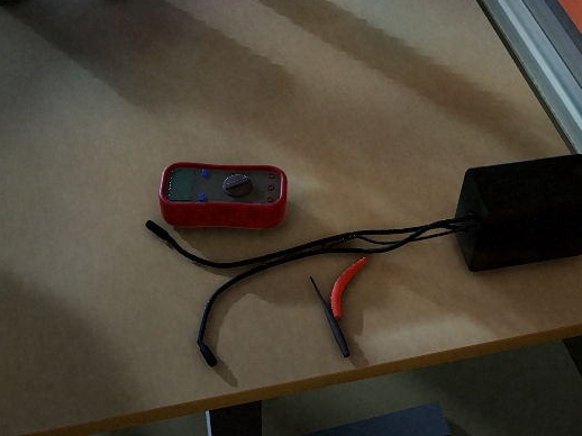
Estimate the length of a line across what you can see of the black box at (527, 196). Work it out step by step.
Physical size ≈ 12.2 cm
Edges: (522, 160), (537, 262)
Apparent size = √((537 - 522)² + (262 - 160)²) = 103 px
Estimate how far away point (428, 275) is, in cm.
100.9
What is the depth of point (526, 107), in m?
1.202
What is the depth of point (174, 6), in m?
1.282
